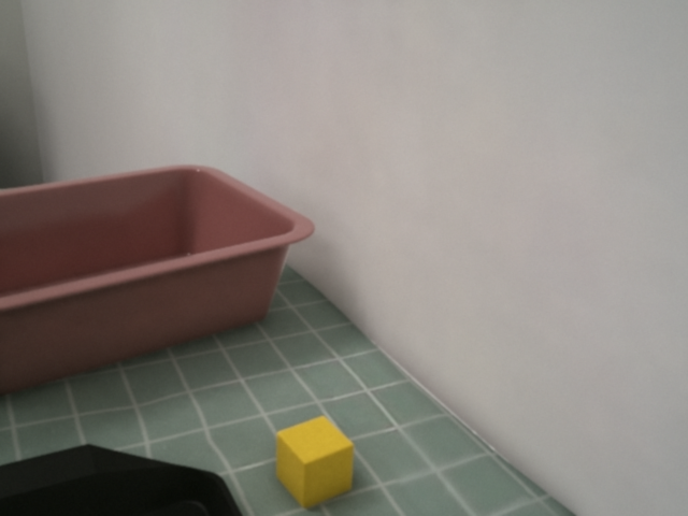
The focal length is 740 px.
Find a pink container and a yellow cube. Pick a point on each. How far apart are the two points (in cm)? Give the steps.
Pink container: at (190, 262), depth ≈ 51.7 cm
Yellow cube: at (313, 468), depth ≈ 40.7 cm
Difference across the image ≈ 14.4 cm
Depth difference = 51.7 - 40.7 = 11.0 cm
Total distance = sqrt(difference across the image^2 + depth difference^2) = sqrt(14.4^2 + 11.0^2) = 18.1 cm
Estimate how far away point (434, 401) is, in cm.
52.0
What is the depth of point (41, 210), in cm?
65.1
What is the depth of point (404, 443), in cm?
47.5
